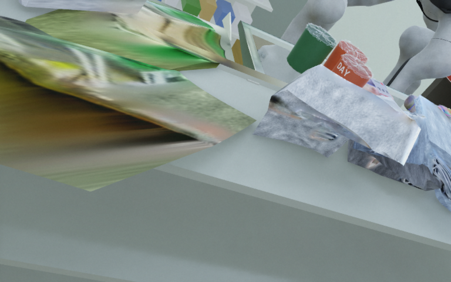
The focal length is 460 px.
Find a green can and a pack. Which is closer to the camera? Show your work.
Green can: at (303, 56), depth ≈ 101.2 cm
Pack: at (60, 129), depth ≈ 48.3 cm
Compare the depths: 48.3 < 101.2
Answer: pack
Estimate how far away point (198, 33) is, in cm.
94.6
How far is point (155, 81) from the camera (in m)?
0.70
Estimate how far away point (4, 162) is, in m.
0.43
